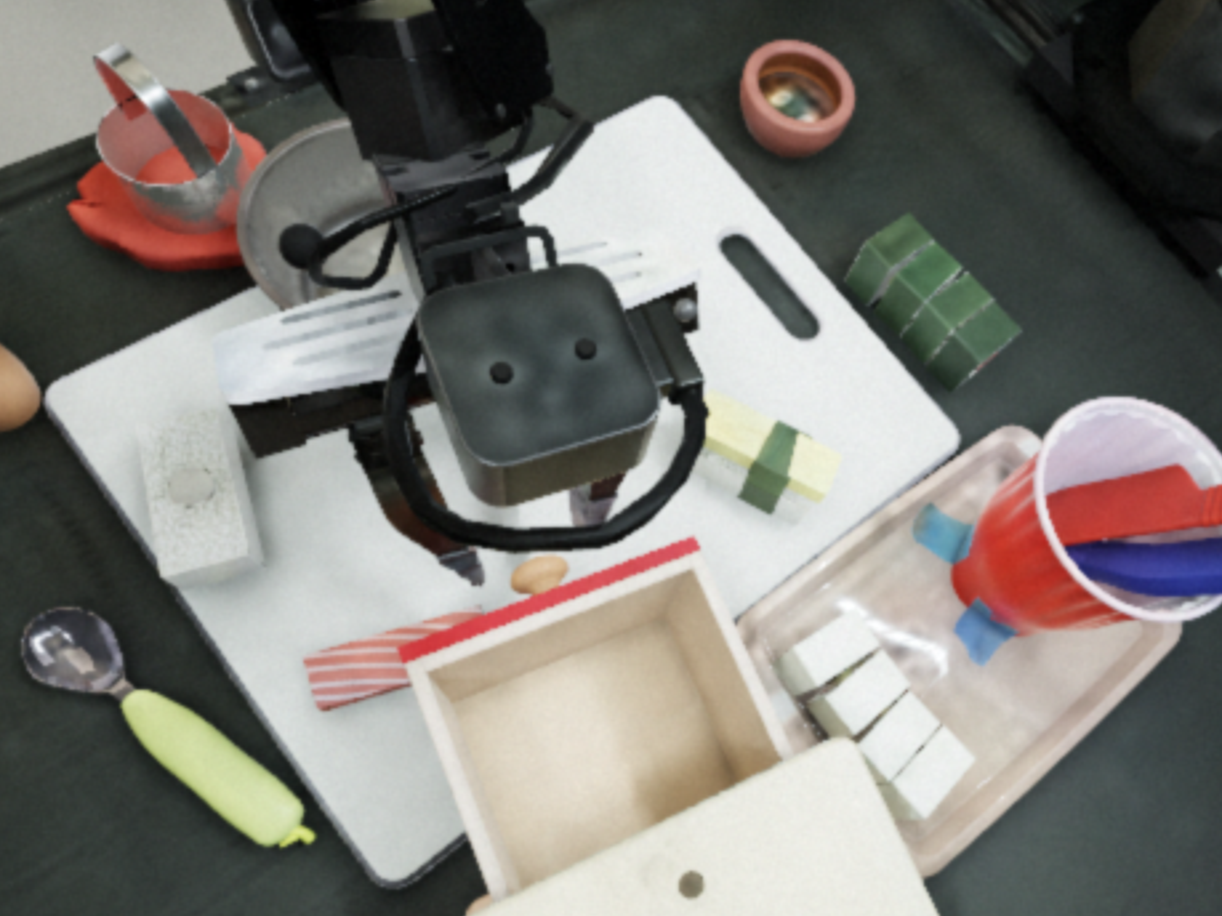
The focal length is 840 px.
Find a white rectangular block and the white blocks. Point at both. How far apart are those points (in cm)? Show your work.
White rectangular block: at (208, 504), depth ≈ 35.6 cm
White blocks: at (794, 669), depth ≈ 39.1 cm
Offset across the image ≈ 26.2 cm
Depth offset = 39.1 - 35.6 = 3.5 cm
Distance = sqrt(offset across the image^2 + depth offset^2) = sqrt(26.2^2 + 3.5^2) = 26.4 cm
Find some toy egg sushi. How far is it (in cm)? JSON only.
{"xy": [736, 440], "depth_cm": 40.2}
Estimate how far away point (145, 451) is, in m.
0.36
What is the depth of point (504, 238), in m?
0.21
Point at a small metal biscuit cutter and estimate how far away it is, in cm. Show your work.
Pixel: (195, 206)
Opposite edges: (114, 174), (215, 104)
Size in the image = sqrt((215 - 114)^2 + (174 - 104)^2) = 123 px
Real size ≈ 5.7 cm
Distance = focal length * real size / size in the image = 840 * 5.7 / 123 = 38.9 cm
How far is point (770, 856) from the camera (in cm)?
28.0
